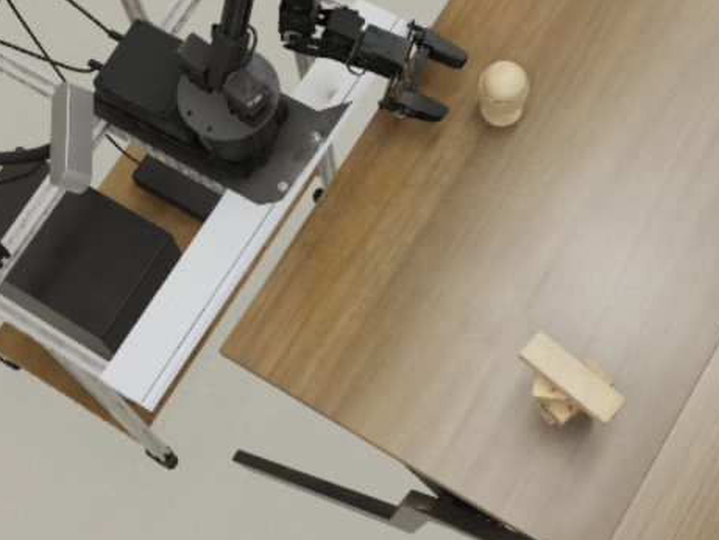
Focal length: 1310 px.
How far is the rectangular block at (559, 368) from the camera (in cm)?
112.3
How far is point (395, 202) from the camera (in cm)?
133.3
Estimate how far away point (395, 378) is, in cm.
127.0
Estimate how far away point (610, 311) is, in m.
1.260
